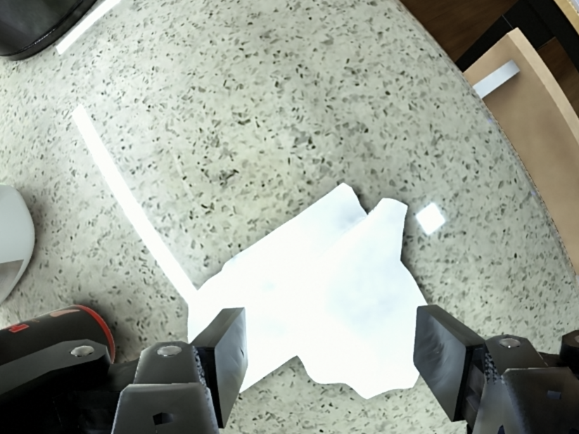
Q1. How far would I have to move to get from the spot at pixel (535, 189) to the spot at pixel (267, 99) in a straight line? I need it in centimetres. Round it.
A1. 18

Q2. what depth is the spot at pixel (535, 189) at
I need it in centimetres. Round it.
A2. 17

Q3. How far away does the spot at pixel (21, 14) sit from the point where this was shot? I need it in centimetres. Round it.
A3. 13

